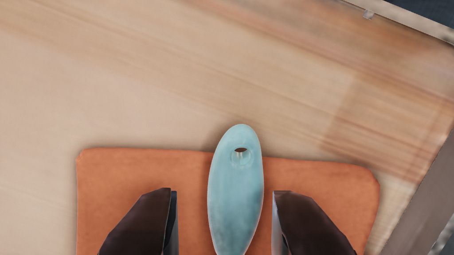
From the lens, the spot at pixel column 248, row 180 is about 16.4cm away.
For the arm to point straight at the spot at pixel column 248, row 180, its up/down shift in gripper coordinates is 1.0cm up.
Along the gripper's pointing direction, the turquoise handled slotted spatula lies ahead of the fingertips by 0.6cm.
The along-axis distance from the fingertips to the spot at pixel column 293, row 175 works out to 1.8cm.
